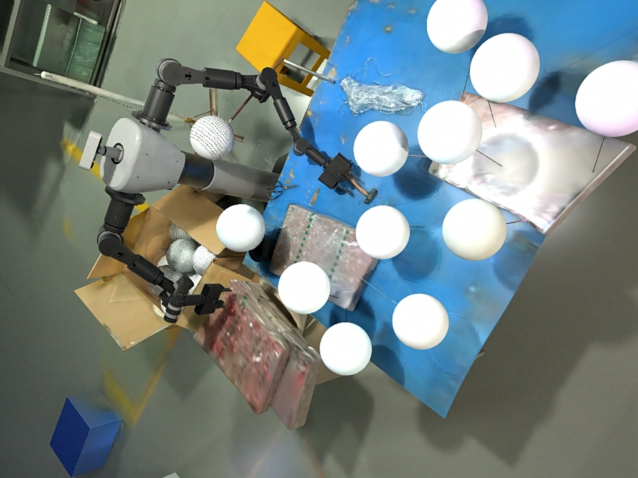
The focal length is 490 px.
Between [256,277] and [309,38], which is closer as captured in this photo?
[256,277]

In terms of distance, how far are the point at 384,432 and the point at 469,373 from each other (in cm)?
61.6

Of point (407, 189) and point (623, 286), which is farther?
point (623, 286)

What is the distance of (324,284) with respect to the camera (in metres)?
1.782

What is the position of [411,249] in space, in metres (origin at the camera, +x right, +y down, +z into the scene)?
(0.377, 0.044, 2.018)

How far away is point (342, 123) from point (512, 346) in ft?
4.449

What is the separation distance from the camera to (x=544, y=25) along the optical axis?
176.6cm

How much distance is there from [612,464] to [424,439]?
868 millimetres

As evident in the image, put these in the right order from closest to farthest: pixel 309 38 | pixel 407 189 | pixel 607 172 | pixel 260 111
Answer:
pixel 607 172 → pixel 407 189 → pixel 309 38 → pixel 260 111

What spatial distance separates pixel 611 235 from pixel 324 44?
2003 millimetres

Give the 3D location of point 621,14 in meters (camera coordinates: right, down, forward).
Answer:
(0.998, -0.743, 1.633)

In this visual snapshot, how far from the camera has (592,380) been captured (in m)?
2.225

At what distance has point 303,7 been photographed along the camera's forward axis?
10.713 feet

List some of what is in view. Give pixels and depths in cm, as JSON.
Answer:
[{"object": "white ball", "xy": [596, 106], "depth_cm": 126.6}, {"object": "yellow stool", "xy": [261, 43], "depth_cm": 283.0}, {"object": "white pole", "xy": [52, 76], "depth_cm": 257.3}]

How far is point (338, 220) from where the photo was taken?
219.5 centimetres

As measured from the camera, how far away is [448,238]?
1.533 meters

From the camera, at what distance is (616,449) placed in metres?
2.161

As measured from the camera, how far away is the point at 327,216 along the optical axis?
7.292 ft
